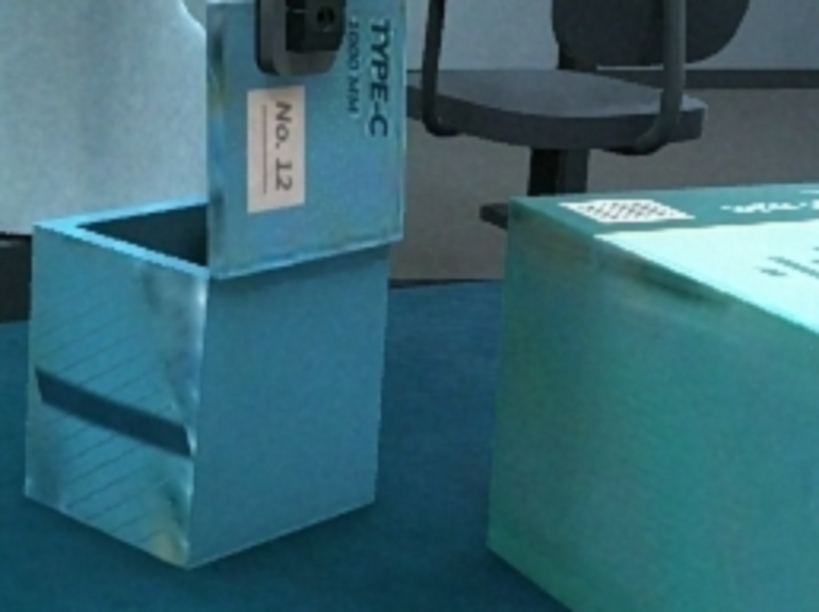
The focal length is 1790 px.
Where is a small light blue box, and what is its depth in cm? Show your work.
Location: (277, 286)
Edges: (206, 564), (225, 0)
Apparent span = sqrt((225 - 206)**2 + (564 - 0)**2) = 564 px
Physical span ~ 14.9 cm
Depth = focal length * physical span / apparent span = 1790 * 14.9 / 564 = 47.3 cm
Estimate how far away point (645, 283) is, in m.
0.426
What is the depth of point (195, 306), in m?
0.453
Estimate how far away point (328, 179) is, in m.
0.475
